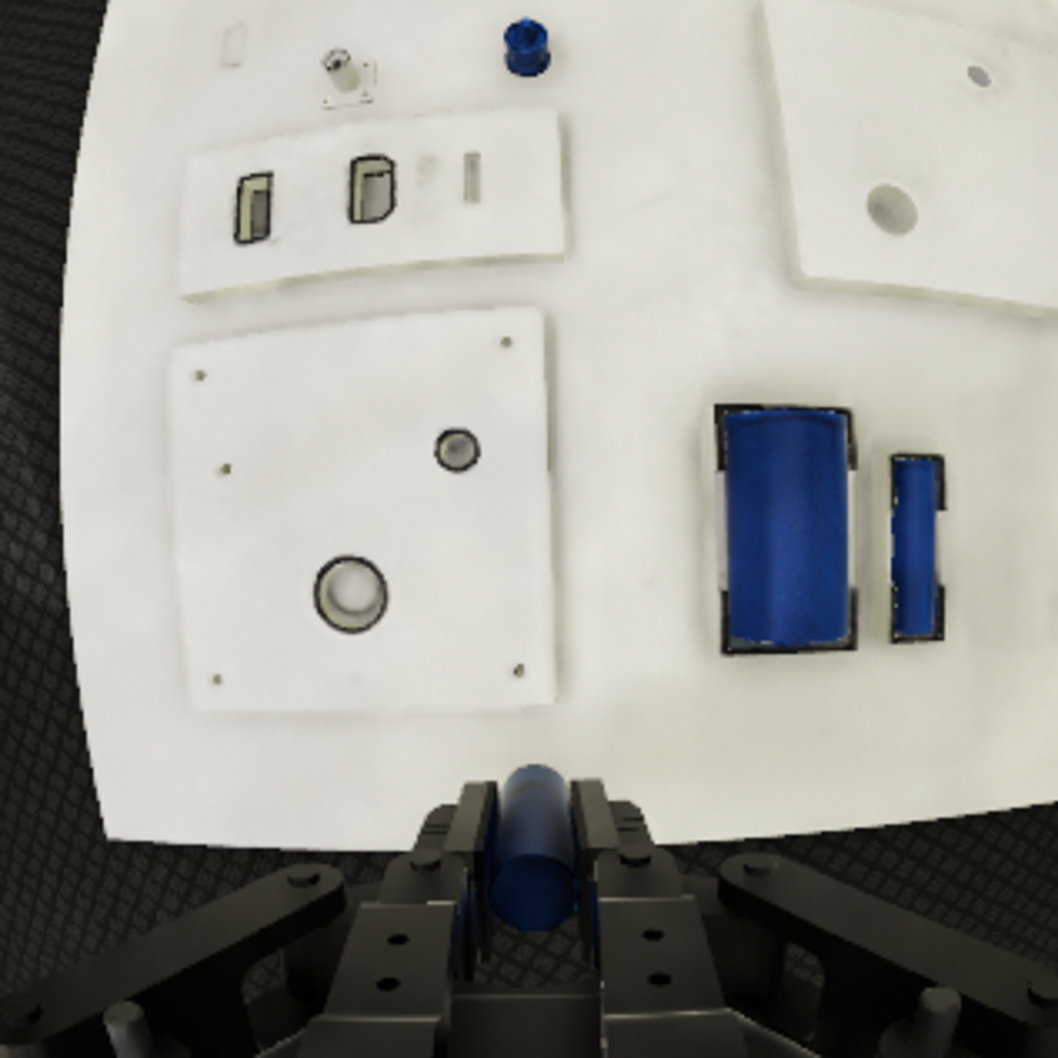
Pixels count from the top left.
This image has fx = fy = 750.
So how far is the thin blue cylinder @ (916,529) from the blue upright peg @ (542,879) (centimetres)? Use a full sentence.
The distance separating the thin blue cylinder @ (916,529) and the blue upright peg @ (542,879) is roughly 14.5 centimetres.
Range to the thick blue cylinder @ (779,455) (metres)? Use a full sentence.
The camera sees the thick blue cylinder @ (779,455) at a depth of 0.173 metres.
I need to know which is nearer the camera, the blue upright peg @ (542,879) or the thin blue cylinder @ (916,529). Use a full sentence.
Between the blue upright peg @ (542,879) and the thin blue cylinder @ (916,529), the lens is nearest to the blue upright peg.
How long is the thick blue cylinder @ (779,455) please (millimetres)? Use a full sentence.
In the real world, the longest dimension of the thick blue cylinder @ (779,455) is about 58 millimetres.
